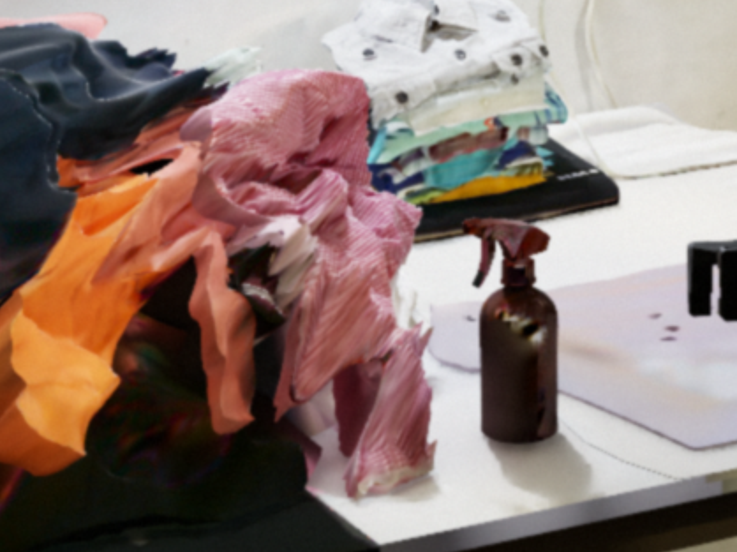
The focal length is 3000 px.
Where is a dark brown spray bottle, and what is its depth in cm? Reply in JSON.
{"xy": [512, 399], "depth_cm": 270.8}
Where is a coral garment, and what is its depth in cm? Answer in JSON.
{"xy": [233, 369], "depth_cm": 266.0}
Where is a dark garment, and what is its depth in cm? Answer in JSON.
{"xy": [245, 265], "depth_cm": 271.5}
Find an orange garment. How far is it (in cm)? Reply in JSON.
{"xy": [41, 410], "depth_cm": 254.2}
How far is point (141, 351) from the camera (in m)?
2.712
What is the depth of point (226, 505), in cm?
260.9
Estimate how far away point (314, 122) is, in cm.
282.4
